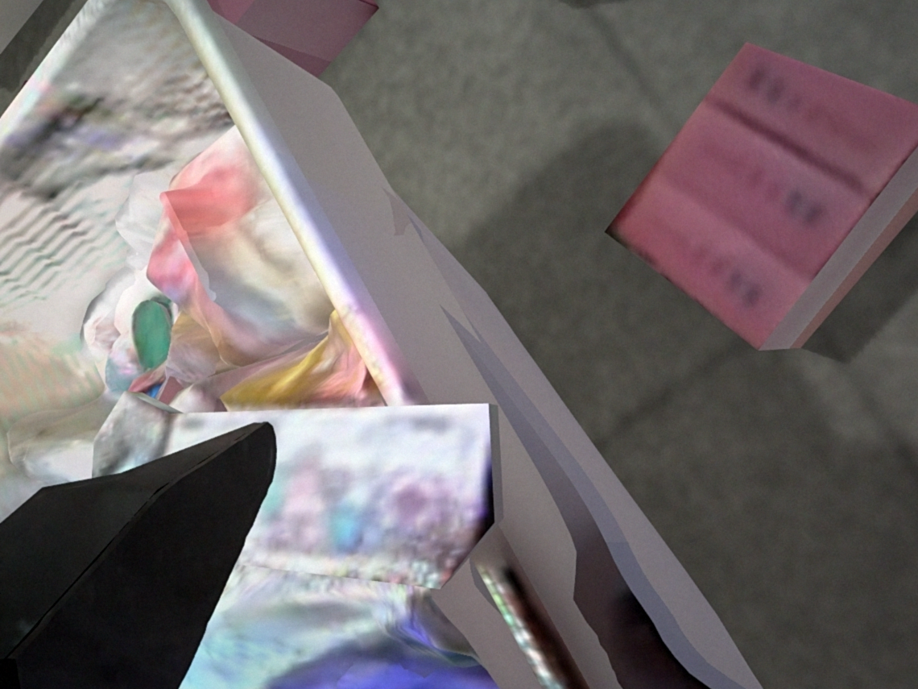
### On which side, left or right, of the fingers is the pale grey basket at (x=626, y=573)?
Right, no doubt.

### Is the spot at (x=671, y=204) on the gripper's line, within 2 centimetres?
no

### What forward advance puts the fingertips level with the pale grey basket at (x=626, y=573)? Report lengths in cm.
It's 10.1 centimetres.

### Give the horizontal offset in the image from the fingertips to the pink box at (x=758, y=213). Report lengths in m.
It's 0.057 metres right.

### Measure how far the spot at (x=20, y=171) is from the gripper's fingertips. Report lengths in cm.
Close to 24.8 centimetres.

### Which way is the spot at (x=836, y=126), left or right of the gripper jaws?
Looks like right.

